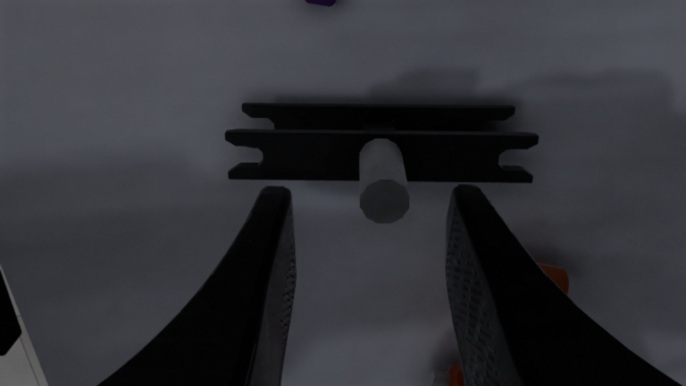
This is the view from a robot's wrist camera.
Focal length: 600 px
Find the distance between pixel <587, 385> and the camera. [centimeters] Just the number.
8.1
Find the distance between pixel <405, 367> and the camera. [centimeters] Just the number.
24.3
Find the distance between pixel <685, 175> and the camera. [centimeters] Just the number.
20.6
Find the distance between pixel <61, 339> and the camera. [centimeters] Just the number.
24.0
Find the distance between pixel <179, 258> and the camera. [centimeters] Just the number.
22.3
Find the distance between pixel <495, 173> and the camera. [centimeters] Just the number.
17.4
Estimate how far from the lens pixel <263, 332> is. [centimeters] Just the number.
9.8
Quick check: how far is pixel <405, 367> from pixel <179, 258> in centimeters? Just the number.
9.9
